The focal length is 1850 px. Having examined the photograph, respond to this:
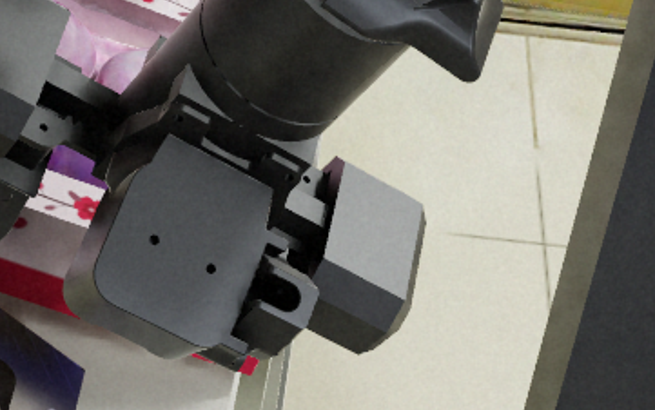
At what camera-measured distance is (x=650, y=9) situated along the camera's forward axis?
1128 millimetres

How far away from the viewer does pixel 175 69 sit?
0.58 m

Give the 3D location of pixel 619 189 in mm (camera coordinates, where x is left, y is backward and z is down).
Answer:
(-181, -1144, -10)

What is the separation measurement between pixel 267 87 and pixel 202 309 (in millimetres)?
71

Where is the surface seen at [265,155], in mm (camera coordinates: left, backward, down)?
(19, -576, -16)

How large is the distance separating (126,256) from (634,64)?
66.2 centimetres

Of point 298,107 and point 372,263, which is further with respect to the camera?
point 372,263

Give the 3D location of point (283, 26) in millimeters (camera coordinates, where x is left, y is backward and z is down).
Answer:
(13, -537, -52)

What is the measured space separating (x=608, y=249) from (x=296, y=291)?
24.92 inches

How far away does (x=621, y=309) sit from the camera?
1.21 m

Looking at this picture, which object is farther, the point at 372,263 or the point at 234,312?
the point at 372,263

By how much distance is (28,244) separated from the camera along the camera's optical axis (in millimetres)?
694

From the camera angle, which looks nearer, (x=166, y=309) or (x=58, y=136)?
(x=166, y=309)

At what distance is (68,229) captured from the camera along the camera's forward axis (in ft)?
2.26

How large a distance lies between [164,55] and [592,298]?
0.67 metres

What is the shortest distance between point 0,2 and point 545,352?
33.60 inches

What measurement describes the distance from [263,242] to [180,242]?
0.091 ft

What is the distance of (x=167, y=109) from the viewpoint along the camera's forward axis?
56.6 cm

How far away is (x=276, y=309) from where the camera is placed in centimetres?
56.7

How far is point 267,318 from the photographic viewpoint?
56.7 cm

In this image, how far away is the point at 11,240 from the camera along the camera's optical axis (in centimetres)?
69.3
